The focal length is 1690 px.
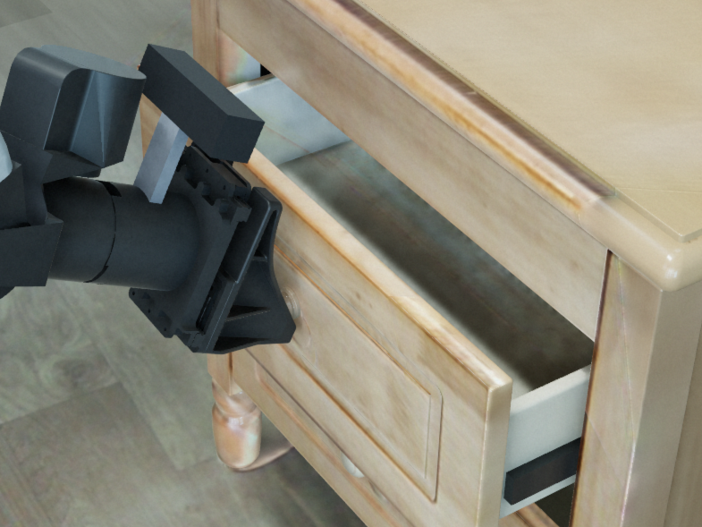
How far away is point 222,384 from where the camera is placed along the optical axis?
4.472ft

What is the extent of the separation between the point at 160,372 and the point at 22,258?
0.689m

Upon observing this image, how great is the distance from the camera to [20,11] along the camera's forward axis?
2.046m

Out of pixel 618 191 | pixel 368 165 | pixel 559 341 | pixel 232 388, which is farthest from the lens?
pixel 232 388

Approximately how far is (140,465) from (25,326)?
0.222 m

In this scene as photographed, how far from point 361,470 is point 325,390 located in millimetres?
54

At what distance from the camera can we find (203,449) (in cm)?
144.4

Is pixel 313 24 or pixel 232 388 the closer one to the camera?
pixel 313 24

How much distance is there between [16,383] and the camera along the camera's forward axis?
150.7cm

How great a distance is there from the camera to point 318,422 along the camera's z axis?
3.503ft

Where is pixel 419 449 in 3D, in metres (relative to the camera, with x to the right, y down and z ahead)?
(0.039, 0.106, 0.962)

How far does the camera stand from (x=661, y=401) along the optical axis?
34.87 inches

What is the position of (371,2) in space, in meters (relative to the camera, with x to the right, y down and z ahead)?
(0.012, -0.151, 0.984)

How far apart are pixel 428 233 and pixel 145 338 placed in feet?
1.565

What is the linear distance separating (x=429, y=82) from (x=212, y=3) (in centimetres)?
27.0

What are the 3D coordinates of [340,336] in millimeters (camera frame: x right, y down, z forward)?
(-6, 43, 1001)

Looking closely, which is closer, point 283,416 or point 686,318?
point 686,318

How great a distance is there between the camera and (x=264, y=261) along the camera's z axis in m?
0.973

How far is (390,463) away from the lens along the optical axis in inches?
39.39

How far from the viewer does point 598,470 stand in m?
0.933

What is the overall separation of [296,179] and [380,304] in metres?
0.282

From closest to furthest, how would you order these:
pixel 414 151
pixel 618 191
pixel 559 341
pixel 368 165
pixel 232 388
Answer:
pixel 618 191
pixel 414 151
pixel 559 341
pixel 368 165
pixel 232 388

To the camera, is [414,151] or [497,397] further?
[414,151]
